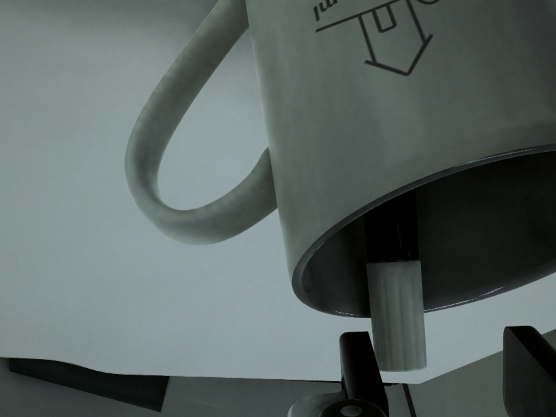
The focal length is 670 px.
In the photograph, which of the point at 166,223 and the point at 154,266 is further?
the point at 154,266

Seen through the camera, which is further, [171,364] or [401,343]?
[171,364]

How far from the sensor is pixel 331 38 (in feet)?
0.475

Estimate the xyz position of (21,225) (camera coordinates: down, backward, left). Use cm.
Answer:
(0.9, -35.4, 13.4)

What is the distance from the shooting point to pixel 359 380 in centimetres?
13.5

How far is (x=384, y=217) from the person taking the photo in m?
0.174

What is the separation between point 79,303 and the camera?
457mm

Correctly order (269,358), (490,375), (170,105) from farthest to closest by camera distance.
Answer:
(490,375) > (269,358) > (170,105)

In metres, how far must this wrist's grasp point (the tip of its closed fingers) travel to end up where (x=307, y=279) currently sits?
0.038

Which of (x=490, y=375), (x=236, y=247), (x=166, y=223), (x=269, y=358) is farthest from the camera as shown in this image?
(x=490, y=375)

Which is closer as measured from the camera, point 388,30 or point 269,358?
point 388,30

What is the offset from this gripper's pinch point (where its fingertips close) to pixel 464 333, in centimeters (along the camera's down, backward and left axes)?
(9.6, -56.2, -16.3)

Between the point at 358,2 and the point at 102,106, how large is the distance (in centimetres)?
16.6

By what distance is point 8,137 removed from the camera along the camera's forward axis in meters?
0.288

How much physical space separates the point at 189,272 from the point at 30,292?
10.1 centimetres

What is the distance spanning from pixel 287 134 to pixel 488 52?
1.80 inches

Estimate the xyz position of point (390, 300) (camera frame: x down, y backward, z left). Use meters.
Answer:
(0.023, -0.172, -0.029)

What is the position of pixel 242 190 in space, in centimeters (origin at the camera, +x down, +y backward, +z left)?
(-0.4, -16.6, 0.9)

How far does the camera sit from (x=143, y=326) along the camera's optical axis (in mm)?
519

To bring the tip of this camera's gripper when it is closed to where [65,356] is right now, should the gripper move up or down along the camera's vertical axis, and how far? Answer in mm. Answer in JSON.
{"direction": "down", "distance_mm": 81}

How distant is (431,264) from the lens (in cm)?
19.5

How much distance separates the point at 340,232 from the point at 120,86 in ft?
0.428

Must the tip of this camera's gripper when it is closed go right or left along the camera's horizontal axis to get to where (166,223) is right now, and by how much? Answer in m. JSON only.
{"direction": "left", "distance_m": 0.066}

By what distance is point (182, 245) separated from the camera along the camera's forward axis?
411mm

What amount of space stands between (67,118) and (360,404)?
0.208 meters

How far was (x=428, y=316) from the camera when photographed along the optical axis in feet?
2.115

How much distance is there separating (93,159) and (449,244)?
0.184 metres
